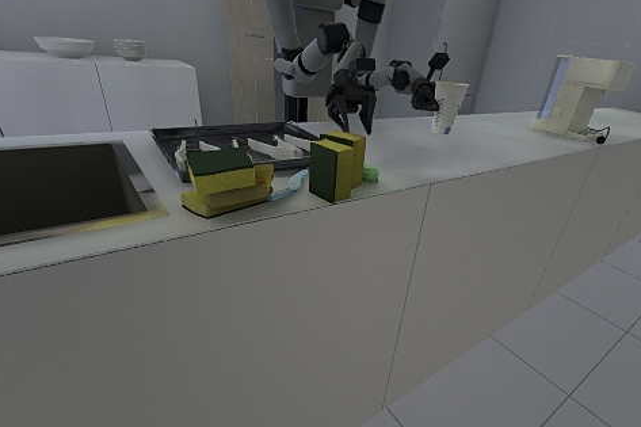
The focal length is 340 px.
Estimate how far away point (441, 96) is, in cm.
89.4
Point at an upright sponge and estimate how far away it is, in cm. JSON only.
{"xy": [331, 185], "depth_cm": 58.7}
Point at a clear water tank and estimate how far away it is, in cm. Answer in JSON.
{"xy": [549, 100], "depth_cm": 138.5}
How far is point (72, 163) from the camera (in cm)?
72.4
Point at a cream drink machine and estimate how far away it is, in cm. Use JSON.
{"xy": [577, 100], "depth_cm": 130.4}
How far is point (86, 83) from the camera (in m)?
1.833
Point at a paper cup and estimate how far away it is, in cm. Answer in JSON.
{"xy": [450, 95], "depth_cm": 88.1}
